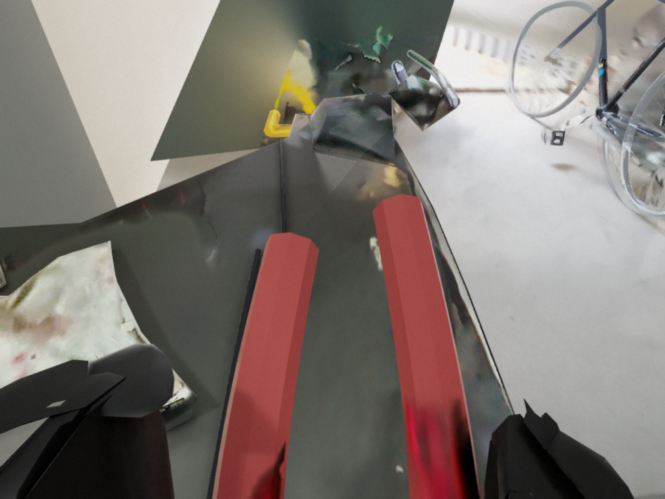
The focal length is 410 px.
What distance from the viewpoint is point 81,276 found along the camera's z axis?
27.5 centimetres

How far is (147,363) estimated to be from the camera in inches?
2.22

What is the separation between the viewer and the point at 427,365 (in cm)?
8.5

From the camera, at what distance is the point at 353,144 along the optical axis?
45.7 centimetres

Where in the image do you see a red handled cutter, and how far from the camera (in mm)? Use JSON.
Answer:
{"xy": [433, 417], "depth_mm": 81}

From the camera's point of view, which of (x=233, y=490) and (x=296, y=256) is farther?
(x=296, y=256)

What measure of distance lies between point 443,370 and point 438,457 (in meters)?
0.016

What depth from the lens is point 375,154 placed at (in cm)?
45.5

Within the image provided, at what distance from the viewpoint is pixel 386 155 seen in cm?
45.3

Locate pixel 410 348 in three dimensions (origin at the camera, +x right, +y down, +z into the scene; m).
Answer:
(0.017, 0.021, 0.088)

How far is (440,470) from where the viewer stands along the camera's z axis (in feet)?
0.250

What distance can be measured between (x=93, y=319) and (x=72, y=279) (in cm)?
4.3

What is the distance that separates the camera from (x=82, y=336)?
0.789 feet

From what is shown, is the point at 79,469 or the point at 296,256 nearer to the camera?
the point at 79,469

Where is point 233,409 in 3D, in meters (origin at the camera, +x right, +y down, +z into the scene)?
(-0.020, 0.032, 0.082)

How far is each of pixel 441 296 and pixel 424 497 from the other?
41mm

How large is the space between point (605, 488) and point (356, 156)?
0.434m

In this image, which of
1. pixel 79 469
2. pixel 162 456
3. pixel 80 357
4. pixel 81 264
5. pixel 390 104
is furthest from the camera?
pixel 390 104

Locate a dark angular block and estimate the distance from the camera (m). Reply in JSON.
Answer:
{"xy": [338, 121], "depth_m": 0.447}
